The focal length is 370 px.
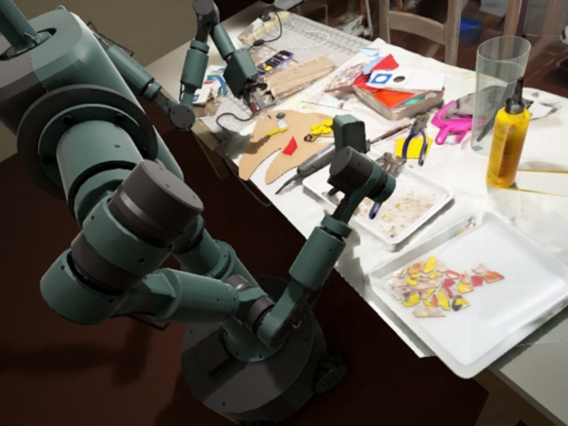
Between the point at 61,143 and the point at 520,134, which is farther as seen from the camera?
the point at 520,134

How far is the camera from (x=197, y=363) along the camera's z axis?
127.1 cm

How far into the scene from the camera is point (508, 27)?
1053mm

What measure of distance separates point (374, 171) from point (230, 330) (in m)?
0.771

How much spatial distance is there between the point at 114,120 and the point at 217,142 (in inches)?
30.59

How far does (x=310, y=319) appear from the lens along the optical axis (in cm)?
125.5

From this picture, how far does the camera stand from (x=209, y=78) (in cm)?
141.3

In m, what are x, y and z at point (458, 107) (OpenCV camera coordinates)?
(0.455, -0.274, 0.963)

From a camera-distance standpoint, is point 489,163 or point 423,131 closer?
point 489,163

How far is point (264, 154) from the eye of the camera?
110.9 centimetres

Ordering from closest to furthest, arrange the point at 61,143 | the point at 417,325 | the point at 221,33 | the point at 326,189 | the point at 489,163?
the point at 61,143, the point at 417,325, the point at 489,163, the point at 326,189, the point at 221,33

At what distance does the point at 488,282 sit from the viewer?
2.209ft

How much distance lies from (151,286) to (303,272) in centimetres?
24.4

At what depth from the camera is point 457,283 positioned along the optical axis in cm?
68.7

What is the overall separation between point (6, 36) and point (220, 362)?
3.353ft

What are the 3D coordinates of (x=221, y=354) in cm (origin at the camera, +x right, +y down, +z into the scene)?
(-20.7, 46.9, 122.3)

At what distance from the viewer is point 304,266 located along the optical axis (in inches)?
22.89

